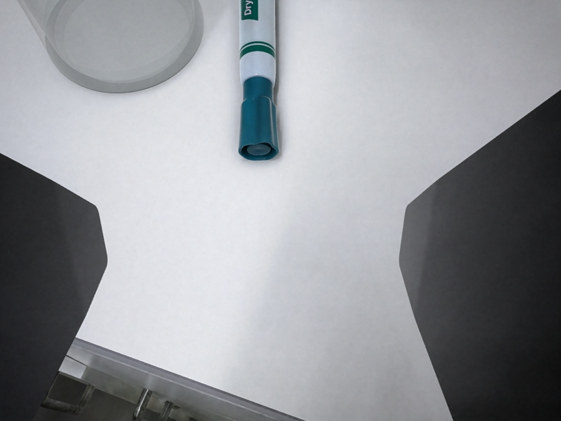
Sideways, where's the spot at pixel (447, 80) compared to the fingertips in centimetres? A rough figure will do. Return JSON. Count right as positive. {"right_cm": 9}
Would the gripper still be short of the dry erase marker at (252, 17) after advancing 10 centimetres in the direction it points? Return JSON. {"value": true}
How far forward until the jaws are level with the spot at pixel (44, 52) in centimetres? A rough figure will do. Return JSON. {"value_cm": 20}
How far must you still advance to be level with the spot at pixel (447, 80) in centimetres? A rough figure will do. Return JSON. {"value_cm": 19}
